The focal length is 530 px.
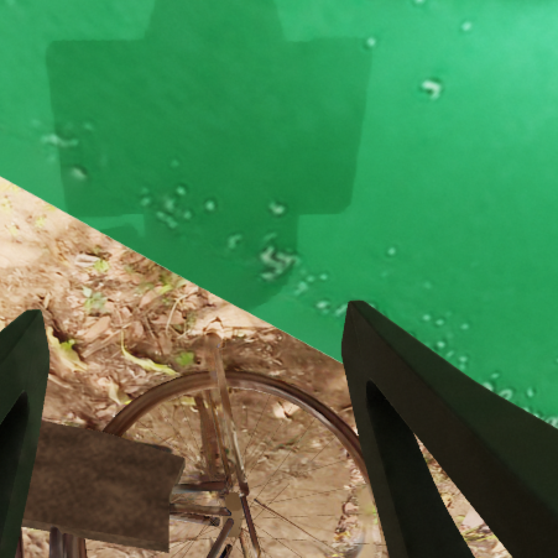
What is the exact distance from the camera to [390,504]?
0.10 m

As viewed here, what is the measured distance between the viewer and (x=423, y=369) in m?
0.09

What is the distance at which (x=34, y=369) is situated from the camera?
97 mm

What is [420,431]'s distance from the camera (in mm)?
86

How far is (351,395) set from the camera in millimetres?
114

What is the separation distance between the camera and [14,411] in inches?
3.72
